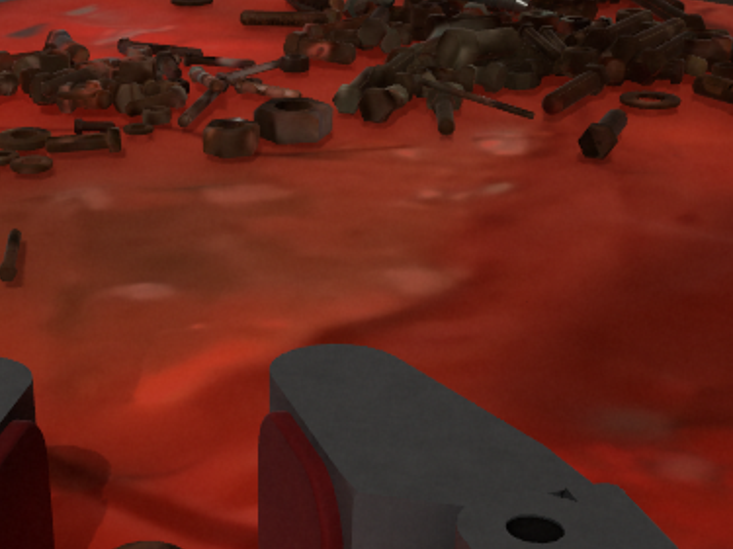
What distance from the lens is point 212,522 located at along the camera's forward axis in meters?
0.202

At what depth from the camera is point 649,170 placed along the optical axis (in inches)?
15.12

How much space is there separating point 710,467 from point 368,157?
0.612ft

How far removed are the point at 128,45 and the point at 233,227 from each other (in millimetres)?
196

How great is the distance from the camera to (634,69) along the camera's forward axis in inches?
18.02

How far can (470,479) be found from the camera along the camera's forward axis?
14.7cm

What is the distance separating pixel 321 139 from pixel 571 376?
0.171 m

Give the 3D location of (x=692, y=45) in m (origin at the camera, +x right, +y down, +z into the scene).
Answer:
(0.112, -0.079, 0.476)

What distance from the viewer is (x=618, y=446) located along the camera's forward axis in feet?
0.764

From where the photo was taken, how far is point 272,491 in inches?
6.62

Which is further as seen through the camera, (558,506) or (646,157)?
(646,157)

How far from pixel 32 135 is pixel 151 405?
18.1 centimetres

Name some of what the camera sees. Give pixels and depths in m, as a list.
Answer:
- nut (300, 120): 0.392 m
- rusty bolt (448, 47): 0.448 m

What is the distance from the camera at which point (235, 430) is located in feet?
0.757

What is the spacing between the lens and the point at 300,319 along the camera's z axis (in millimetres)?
278

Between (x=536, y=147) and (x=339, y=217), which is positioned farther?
(x=536, y=147)

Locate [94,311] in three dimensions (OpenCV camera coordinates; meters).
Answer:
(-0.061, 0.008, 0.280)
